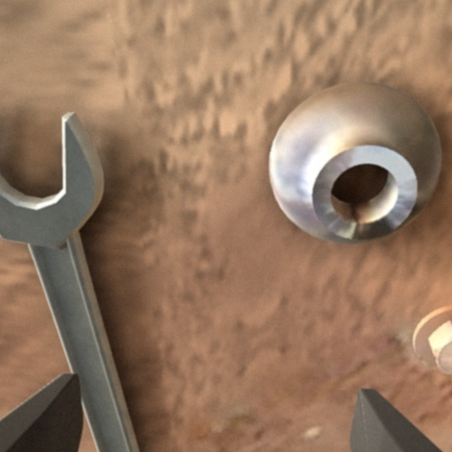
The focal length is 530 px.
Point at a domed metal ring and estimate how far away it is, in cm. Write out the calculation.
Position in the image: (344, 129)
Edge pixels: (269, 162), (441, 162)
Apparent span = 441 - 269 = 172 px
Real span ~ 4.1 cm
Distance from the camera = focal length * real span / apparent span = 530 * 4.1 / 172 = 12.6 cm
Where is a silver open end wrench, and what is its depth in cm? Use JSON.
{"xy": [77, 328], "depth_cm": 16.5}
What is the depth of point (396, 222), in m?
0.122
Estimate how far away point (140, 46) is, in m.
0.132
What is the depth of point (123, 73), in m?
0.135
